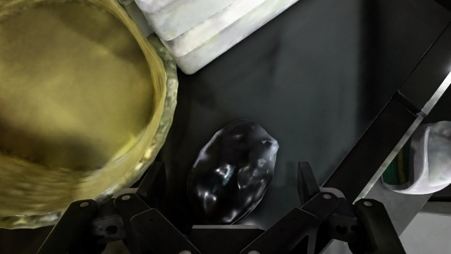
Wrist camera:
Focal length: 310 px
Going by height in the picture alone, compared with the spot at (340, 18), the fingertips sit lower.
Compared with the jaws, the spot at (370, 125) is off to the right.
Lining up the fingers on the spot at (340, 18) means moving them 0.09m to the right and 0.09m up.
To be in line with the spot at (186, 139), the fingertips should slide 0.04m to the left.
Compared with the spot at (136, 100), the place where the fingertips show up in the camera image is lower.
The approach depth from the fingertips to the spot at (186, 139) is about 0.04m.
